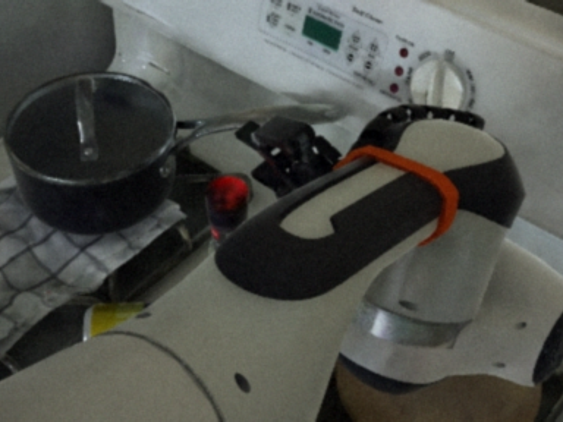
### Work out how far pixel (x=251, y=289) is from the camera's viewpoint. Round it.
41 cm

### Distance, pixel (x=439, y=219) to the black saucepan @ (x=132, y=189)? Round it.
43 cm

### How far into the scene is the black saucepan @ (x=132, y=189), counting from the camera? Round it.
87 cm

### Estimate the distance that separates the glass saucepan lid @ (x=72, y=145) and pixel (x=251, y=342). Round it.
52 cm

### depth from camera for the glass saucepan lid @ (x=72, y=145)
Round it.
86 cm

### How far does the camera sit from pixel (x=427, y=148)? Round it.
54 cm

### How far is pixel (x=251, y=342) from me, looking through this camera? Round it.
40 cm

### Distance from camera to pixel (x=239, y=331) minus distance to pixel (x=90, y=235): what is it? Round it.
-50 cm

